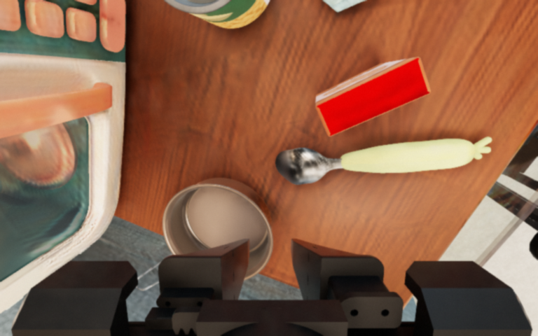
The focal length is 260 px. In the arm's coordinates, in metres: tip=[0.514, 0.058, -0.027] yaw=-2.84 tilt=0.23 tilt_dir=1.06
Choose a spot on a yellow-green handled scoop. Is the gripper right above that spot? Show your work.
Yellow-green handled scoop: pixel (290, 162)
Where the gripper would land: (278, 213)
Error right in the picture ~ 0.010 m
Error up in the picture ~ 0.053 m
Picture right, in the arm's axes = (cos(yaw), sin(yaw)) = (cos(-2.84), sin(-2.84)) = (-0.955, -0.297)
Picture up, in the arm's axes = (-sin(yaw), cos(yaw)) = (0.297, -0.955)
Move = error right * picture right + error up * picture up = 0.010 * (-0.955, -0.297) + 0.053 * (0.297, -0.955) = (0.006, -0.054) m
Target = tip + move = (0.514, 0.058) + (0.006, -0.054) = (0.520, 0.004) m
Length of the move = sqrt(0.006**2 + (-0.054)**2) = 0.054 m
Lined up (within 0.02 m)? 0.054 >= 0.02, so no
